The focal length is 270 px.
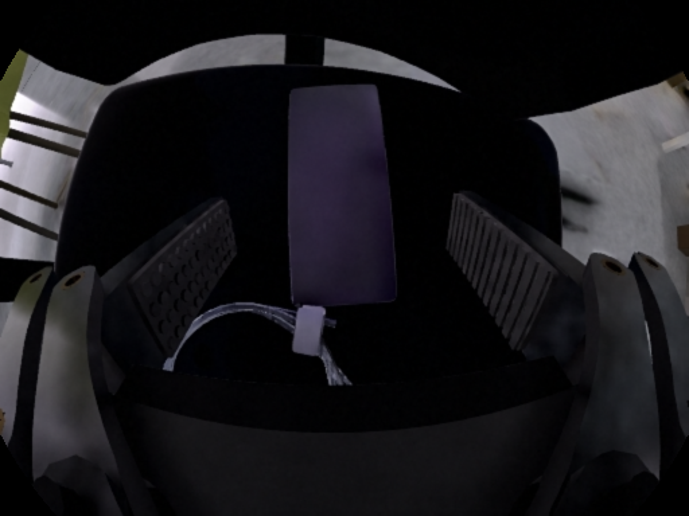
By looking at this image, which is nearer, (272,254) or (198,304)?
(198,304)

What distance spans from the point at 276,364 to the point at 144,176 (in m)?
0.181

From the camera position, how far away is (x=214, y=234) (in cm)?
7.6

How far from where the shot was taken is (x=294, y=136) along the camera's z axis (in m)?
0.157

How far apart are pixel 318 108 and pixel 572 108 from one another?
173mm

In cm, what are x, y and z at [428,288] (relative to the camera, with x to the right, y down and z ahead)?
(5.4, 1.9, 16.5)

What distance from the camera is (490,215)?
66mm

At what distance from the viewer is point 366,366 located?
162mm

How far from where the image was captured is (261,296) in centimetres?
16.4

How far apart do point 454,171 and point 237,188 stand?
0.493 ft

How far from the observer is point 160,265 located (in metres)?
0.050

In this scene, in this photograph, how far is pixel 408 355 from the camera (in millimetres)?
163

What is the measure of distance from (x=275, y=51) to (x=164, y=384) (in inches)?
38.15

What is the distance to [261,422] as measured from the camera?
2.0 cm

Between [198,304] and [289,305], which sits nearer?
[198,304]

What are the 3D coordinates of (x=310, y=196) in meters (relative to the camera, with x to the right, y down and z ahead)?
(-0.020, -0.036, 0.155)

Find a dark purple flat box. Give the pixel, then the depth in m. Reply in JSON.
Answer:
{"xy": [339, 182], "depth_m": 0.156}

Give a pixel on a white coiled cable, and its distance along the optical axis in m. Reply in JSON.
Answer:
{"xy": [306, 325], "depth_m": 0.147}

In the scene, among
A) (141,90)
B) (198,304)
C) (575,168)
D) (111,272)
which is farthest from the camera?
(575,168)
